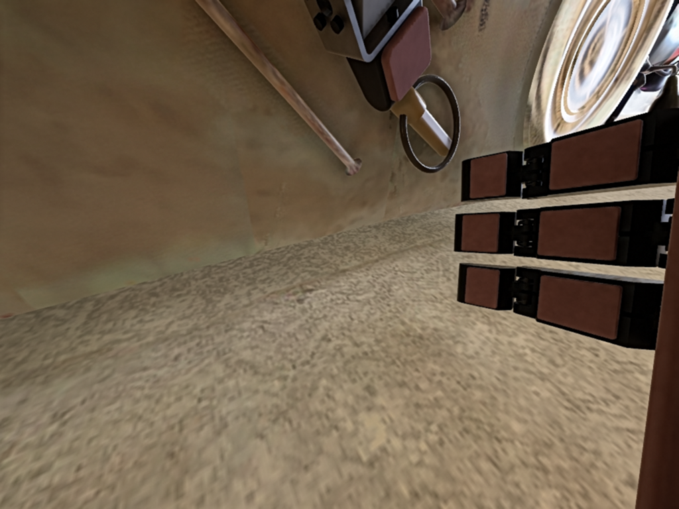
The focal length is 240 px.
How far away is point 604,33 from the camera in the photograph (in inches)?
6.91

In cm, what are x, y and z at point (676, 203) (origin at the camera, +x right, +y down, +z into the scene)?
(1.7, -0.3, 1.2)

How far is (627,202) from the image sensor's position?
0.103 m

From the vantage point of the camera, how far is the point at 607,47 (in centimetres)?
18.5

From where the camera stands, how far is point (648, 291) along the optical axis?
10.0 cm

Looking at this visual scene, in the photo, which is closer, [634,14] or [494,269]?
[494,269]

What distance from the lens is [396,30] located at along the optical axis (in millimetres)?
81

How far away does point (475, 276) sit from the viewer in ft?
0.503

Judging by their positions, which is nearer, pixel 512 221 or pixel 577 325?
pixel 577 325

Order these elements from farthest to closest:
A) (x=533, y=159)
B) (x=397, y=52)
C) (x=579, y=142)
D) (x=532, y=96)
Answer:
(x=532, y=96), (x=533, y=159), (x=579, y=142), (x=397, y=52)

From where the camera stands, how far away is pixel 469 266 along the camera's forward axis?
15.8 centimetres

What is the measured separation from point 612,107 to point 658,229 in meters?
0.214

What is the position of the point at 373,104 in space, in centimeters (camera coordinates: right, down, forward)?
(1.5, -6.6, 10.7)

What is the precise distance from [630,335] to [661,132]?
82 millimetres

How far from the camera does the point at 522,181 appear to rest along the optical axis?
0.461 ft

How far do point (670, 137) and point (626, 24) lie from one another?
0.183 metres
